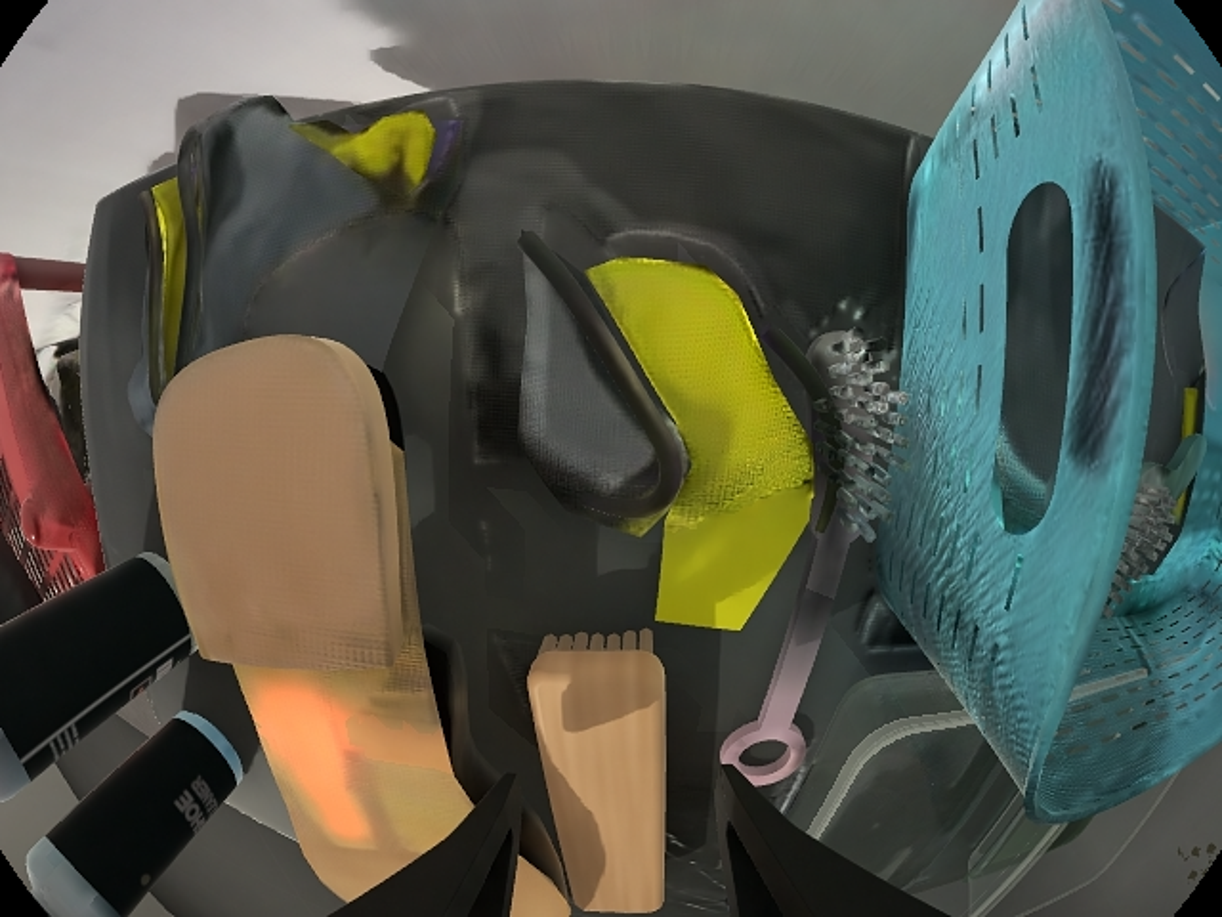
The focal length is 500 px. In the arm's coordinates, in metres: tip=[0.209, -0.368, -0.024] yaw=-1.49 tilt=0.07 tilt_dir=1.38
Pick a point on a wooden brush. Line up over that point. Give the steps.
Wooden brush: at (604, 847)
Where the gripper would land: (621, 749)
Error right in the picture ≈ -0.005 m
Error up in the picture ≈ -0.053 m
Picture right, in the arm's axes = (cos(yaw), sin(yaw)) = (cos(-1.49), sin(-1.49)) = (0.081, -0.997)
Picture up, in the arm's axes = (-sin(yaw), cos(yaw)) = (0.997, 0.081)
Move = error right × picture right + error up × picture up = -0.005 × (0.081, -0.997) + (-0.053) × (0.997, 0.081) = (-0.053, 0.001) m
Goal = tip + move = (0.209, -0.368) + (-0.053, 0.001) = (0.156, -0.367) m
Length of the move = √((-0.053)² + 0.001²) = 0.053 m
Lined up to begin with (within 0.02 m)? 0.053 ≥ 0.02, so no
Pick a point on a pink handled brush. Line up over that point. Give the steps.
Pink handled brush: at (842, 373)
Where the gripper would land: (621, 749)
Error right in the picture ≈ 0.052 m
Error up in the picture ≈ 0.101 m
Picture right, in the arm's axes = (cos(yaw), sin(yaw)) = (cos(-1.49), sin(-1.49)) = (0.081, -0.997)
Picture up, in the arm's axes = (-sin(yaw), cos(yaw)) = (0.997, 0.081)
Move = error right × picture right + error up × picture up = 0.052 × (0.081, -0.997) + 0.101 × (0.997, 0.081) = (0.105, -0.044) m
Goal = tip + move = (0.209, -0.368) + (0.105, -0.044) = (0.314, -0.412) m
Length of the move = √(0.105² + (-0.044)²) = 0.114 m
Lined up to begin with (within 0.02 m)? 0.114 ≥ 0.02, so no
